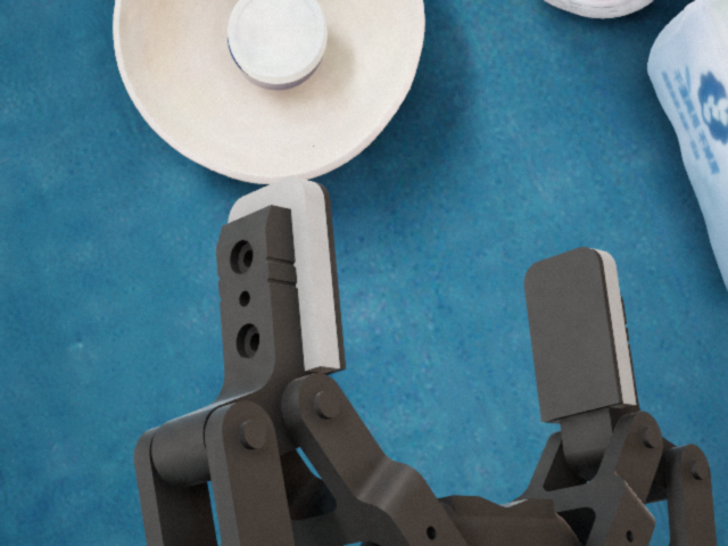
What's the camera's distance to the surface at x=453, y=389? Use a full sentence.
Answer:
The range from the camera to the surface at x=453, y=389 is 61.6 cm.
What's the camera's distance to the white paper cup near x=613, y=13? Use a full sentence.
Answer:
The range from the camera to the white paper cup near x=613, y=13 is 62.0 cm.
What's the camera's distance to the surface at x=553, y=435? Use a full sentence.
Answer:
The range from the camera to the surface at x=553, y=435 is 35.4 cm.
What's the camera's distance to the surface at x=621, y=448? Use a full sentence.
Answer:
The range from the camera to the surface at x=621, y=448 is 33.2 cm.
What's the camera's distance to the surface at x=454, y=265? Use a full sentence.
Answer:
The range from the camera to the surface at x=454, y=265 is 62.1 cm.
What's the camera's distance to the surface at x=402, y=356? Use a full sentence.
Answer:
The range from the camera to the surface at x=402, y=356 is 61.8 cm.
